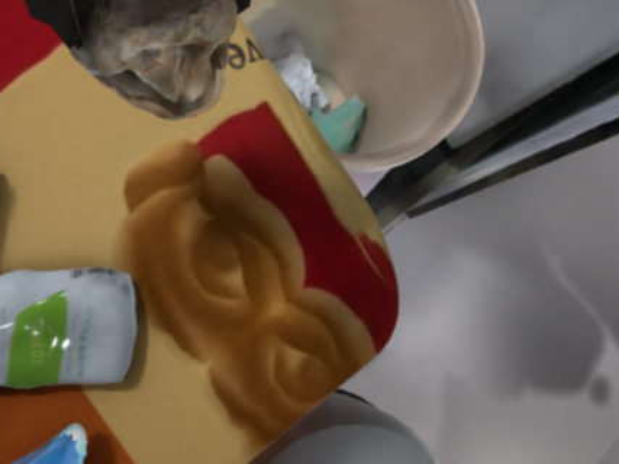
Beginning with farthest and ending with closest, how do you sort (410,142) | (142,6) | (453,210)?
(453,210) > (410,142) > (142,6)

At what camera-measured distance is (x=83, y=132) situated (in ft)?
0.983

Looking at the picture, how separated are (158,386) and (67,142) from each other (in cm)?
15.3

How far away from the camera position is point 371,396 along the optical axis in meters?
0.862

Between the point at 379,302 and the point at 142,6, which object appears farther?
the point at 379,302

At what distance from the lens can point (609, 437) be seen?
97.5 cm

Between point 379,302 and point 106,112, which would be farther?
point 379,302

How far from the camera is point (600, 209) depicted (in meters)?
1.059

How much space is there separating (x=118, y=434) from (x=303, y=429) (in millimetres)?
352

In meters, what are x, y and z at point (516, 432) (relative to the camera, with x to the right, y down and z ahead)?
(0.387, 0.375, 0.923)

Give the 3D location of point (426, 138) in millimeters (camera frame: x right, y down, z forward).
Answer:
(104, -82, 436)

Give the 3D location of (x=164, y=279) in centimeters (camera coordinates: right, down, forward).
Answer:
(-8.7, 2.8, 29.8)

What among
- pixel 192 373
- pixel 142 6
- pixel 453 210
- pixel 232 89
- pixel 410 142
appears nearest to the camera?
pixel 142 6

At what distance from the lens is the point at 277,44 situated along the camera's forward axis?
0.668 m

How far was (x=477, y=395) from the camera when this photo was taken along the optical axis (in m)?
0.915

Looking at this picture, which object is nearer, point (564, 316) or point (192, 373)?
point (192, 373)

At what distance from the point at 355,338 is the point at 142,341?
132 millimetres

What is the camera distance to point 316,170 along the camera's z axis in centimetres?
33.7

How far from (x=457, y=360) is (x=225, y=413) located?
711 mm

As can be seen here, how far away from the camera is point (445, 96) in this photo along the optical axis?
476mm

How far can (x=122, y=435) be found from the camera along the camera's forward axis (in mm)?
279

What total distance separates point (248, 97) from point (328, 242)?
11.0 cm

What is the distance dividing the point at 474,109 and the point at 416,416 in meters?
0.537
